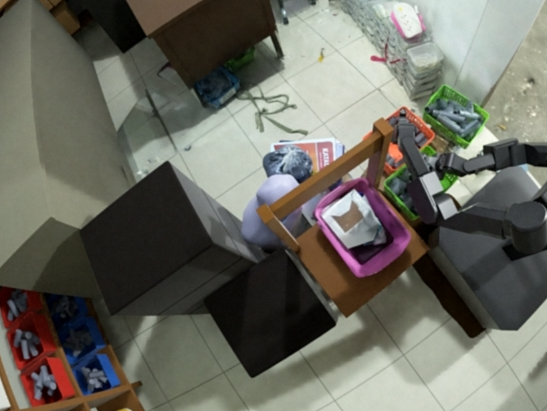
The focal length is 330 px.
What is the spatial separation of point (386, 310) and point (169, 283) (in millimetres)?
1040

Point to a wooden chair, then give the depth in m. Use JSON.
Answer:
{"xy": [334, 268], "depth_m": 1.222}

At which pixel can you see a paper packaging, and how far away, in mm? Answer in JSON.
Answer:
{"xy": [349, 223], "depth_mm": 1178}

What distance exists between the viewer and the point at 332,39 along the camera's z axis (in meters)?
1.999

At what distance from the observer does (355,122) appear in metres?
1.793

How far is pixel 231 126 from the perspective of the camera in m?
1.955

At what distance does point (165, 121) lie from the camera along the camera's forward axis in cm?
207.9

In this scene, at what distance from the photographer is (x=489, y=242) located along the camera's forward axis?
122.5 cm

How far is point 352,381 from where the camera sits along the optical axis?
1420mm

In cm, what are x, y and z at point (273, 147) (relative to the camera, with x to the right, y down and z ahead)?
(0.1, -26.2, 149.0)

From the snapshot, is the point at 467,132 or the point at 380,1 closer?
the point at 467,132

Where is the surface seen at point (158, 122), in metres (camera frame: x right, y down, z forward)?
(-0.775, -0.549, 2.091)

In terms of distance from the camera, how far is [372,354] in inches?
56.66

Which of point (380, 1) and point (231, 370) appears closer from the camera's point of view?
point (231, 370)

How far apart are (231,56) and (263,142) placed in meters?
0.550

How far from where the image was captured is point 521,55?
6.114ft

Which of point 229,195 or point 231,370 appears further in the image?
point 229,195

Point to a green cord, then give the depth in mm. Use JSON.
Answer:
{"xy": [301, 132], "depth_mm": 1841}

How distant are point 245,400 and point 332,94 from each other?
5.803 feet

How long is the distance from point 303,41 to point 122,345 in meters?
2.233
